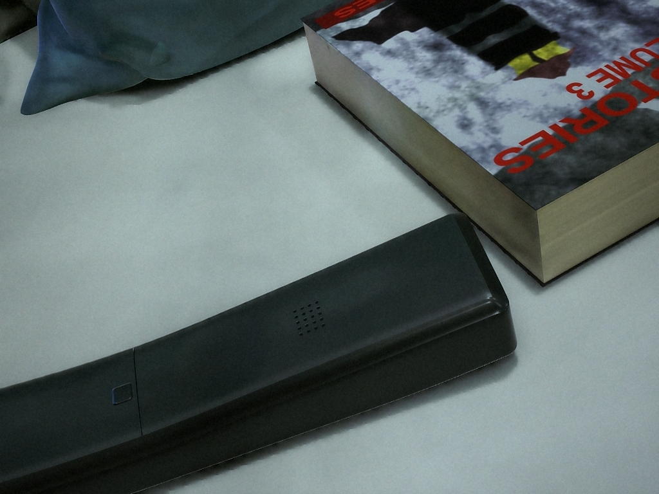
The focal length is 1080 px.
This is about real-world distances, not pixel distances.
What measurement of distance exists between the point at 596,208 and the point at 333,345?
3.69 inches

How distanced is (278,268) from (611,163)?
0.397ft

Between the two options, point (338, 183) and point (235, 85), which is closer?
point (338, 183)

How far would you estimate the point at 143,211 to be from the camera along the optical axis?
1.419 ft

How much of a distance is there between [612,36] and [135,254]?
19.4 cm

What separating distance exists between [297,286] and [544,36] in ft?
0.450

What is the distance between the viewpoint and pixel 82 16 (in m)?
0.482

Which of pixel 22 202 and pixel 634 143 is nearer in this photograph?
pixel 634 143

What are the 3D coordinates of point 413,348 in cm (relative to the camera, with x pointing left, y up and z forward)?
(-2.4, -2.9, 30.7)

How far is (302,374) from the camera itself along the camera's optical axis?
1.019 ft

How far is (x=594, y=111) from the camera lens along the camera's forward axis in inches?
13.79

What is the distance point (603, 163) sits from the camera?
0.330 m

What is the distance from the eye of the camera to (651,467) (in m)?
0.284

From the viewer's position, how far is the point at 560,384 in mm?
311

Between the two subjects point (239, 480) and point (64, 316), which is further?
point (64, 316)

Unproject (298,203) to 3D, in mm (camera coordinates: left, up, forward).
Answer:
(12, 16, 407)

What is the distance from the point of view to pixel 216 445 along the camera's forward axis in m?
0.316

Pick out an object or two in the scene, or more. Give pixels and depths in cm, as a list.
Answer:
- black handset [65, 445]: 31.8 cm
